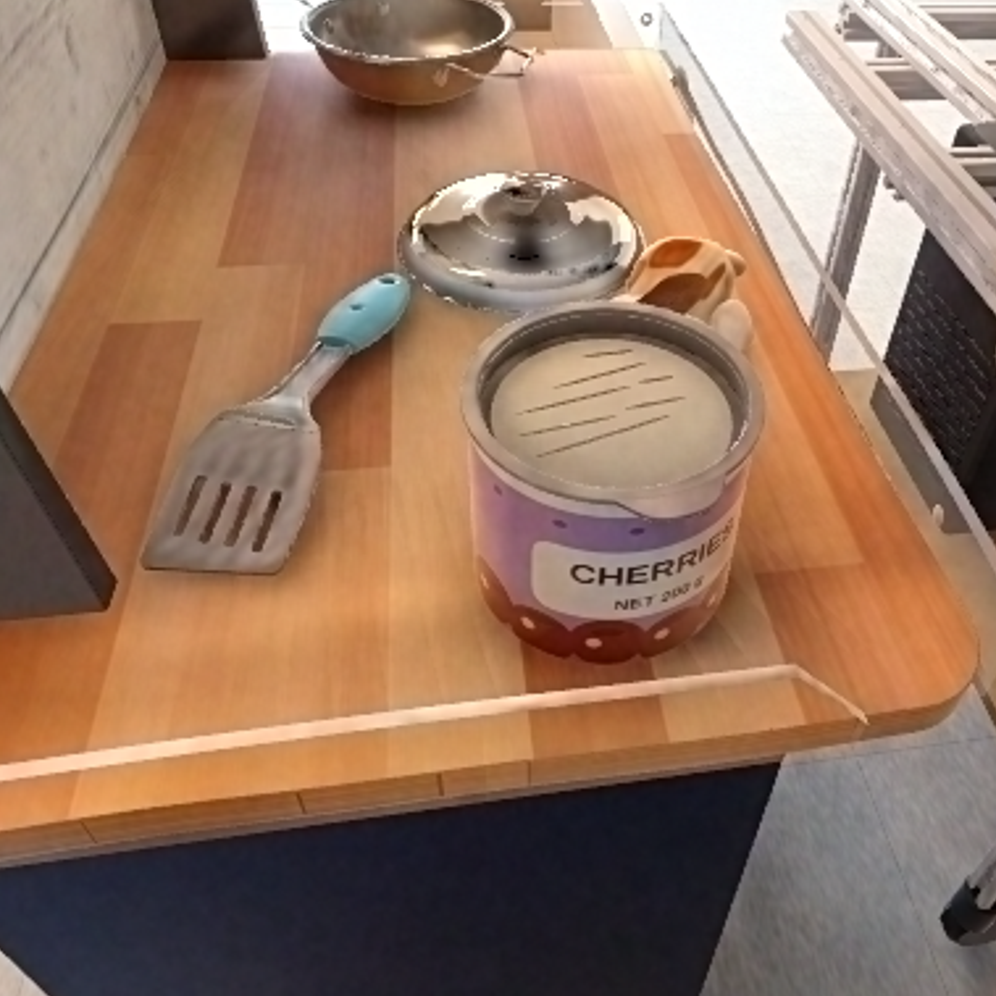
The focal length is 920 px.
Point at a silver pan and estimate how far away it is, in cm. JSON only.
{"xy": [408, 53], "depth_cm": 46.1}
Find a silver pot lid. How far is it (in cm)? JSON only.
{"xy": [508, 235], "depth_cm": 31.8}
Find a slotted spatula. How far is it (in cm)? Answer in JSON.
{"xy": [279, 421], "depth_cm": 23.5}
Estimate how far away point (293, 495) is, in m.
0.226
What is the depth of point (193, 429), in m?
0.257
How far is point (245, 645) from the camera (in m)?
0.206
